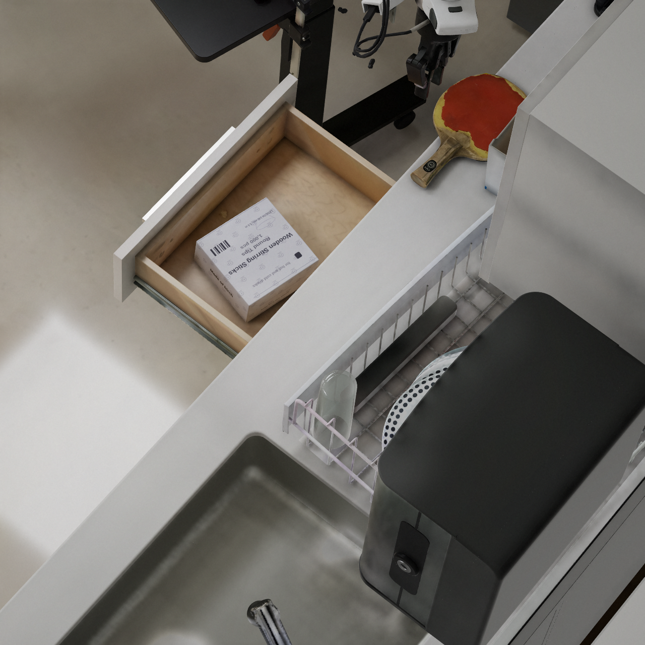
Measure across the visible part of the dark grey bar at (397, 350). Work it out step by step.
Physical size ~ 4.0 cm
Edge pixels: (390, 344), (408, 361)
Size in the image = sqrt((408 - 390)**2 + (361 - 344)**2) = 25 px
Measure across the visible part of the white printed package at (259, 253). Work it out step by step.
Physical size ~ 16.0 cm
Edge pixels: (218, 288), (292, 227)
Size in the image = sqrt((292 - 218)**2 + (288 - 227)**2) = 96 px
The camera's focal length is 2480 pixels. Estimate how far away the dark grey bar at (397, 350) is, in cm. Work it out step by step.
Distance from the camera = focal length * physical size / size in the image = 2480 * 4.0 / 25 = 396.8 cm
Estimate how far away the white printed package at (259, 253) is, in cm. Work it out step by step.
Distance from the camera = focal length * physical size / size in the image = 2480 * 16.0 / 96 = 413.3 cm
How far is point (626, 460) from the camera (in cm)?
334.0
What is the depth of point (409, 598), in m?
3.310
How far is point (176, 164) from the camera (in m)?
5.044
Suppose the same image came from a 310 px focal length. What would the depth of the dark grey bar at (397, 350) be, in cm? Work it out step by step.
Distance from the camera = focal length * physical size / size in the image = 310 * 4.0 / 25 = 49.6 cm
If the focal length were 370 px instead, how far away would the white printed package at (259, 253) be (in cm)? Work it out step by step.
Distance from the camera = focal length * physical size / size in the image = 370 * 16.0 / 96 = 61.7 cm
